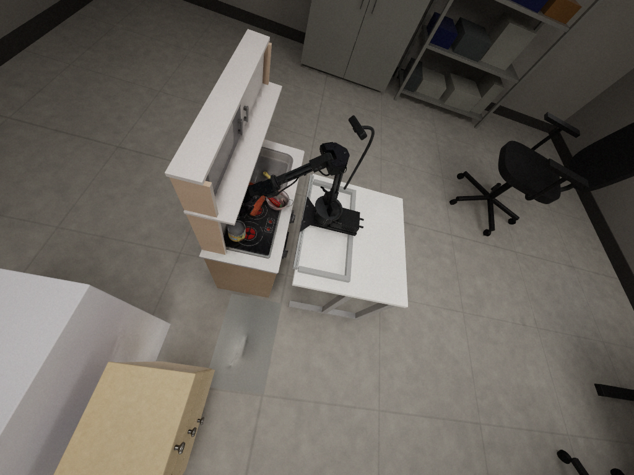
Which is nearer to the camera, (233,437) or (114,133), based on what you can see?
(233,437)

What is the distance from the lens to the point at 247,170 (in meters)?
0.744

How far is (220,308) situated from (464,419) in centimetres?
147.1

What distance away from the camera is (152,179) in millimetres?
1528

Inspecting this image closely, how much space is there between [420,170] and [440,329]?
1.366 meters

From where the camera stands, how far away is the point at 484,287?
1.793m

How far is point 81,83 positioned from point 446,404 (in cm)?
313.1

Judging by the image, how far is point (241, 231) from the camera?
902mm

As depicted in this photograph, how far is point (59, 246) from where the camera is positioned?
1.240 m

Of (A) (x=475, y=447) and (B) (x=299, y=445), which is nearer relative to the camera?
(B) (x=299, y=445)

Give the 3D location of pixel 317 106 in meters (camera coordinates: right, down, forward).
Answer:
(0.009, -1.203, 2.245)

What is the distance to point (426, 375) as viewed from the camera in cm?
140.8

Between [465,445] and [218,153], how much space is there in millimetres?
1810

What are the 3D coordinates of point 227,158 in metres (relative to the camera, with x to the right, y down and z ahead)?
(-0.259, -0.230, 0.708)

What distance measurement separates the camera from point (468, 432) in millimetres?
1330

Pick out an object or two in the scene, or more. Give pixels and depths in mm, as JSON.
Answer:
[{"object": "drawer", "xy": [190, 428], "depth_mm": 807}]

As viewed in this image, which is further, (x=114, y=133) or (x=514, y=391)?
(x=114, y=133)

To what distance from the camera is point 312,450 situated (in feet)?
3.702
